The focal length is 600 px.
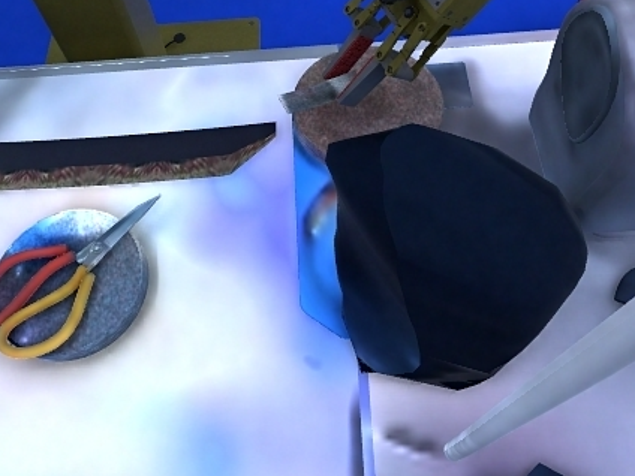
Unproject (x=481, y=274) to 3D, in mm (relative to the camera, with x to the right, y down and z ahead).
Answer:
(115, 25, 442)

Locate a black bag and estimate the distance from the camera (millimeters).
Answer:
(465, 244), 435 millimeters

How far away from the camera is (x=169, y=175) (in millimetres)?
641

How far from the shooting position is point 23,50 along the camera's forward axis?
1.710m

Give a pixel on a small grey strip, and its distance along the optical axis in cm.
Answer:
(327, 92), 58.8 cm

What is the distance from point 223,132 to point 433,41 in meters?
0.254

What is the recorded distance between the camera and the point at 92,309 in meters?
0.559

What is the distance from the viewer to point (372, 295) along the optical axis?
20.40 inches

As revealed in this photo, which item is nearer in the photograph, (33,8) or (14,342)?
(14,342)

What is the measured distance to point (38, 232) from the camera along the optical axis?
1.948 feet

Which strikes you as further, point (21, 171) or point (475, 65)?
point (475, 65)

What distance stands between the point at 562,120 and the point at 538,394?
347 millimetres

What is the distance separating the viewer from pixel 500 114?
666mm

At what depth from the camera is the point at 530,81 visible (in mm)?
684

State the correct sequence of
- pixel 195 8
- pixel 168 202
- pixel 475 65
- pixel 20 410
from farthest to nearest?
pixel 195 8
pixel 475 65
pixel 168 202
pixel 20 410

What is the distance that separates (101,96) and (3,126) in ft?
0.392

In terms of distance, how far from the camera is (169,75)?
0.704 m

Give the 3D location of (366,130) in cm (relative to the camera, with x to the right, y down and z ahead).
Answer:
(5.0, -11.2, 63.3)

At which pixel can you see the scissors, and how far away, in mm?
(15,313), 547 mm

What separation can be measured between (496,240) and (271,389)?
23.9 cm
